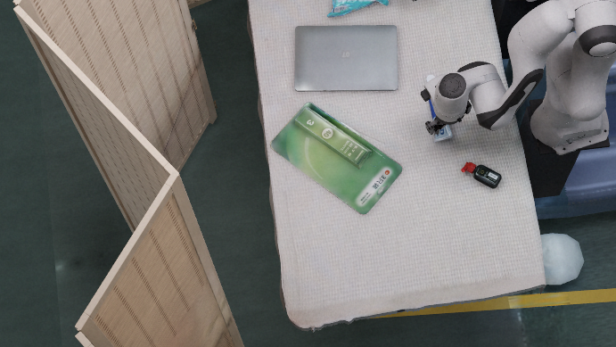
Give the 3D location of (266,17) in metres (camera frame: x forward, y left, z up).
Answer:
(3.734, 0.124, 0.472)

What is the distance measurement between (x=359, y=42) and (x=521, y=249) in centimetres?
78.0

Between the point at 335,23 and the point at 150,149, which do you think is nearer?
the point at 150,149

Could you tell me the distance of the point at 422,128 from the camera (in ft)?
11.783

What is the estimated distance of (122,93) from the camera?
345.7 centimetres

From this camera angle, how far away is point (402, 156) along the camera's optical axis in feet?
11.690

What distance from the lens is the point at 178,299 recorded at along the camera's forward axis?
3.024 meters

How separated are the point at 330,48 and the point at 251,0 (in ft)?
0.966

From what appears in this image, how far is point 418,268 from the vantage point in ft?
11.304

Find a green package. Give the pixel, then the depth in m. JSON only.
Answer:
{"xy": [364, 161], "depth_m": 3.549}

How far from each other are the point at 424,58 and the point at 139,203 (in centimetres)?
95.0

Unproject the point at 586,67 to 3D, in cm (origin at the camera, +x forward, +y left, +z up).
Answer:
(312.8, -70.4, 26.9)

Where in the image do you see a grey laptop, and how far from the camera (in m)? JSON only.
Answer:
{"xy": [352, 64], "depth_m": 3.653}

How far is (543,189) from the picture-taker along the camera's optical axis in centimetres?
389.4

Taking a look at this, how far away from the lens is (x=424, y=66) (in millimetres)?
3661

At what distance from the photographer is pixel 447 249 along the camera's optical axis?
3.462m

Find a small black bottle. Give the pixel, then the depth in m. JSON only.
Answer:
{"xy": [492, 178], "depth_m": 3.501}

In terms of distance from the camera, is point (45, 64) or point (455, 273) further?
point (455, 273)

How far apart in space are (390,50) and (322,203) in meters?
0.517

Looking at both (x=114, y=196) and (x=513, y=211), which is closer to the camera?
(x=513, y=211)
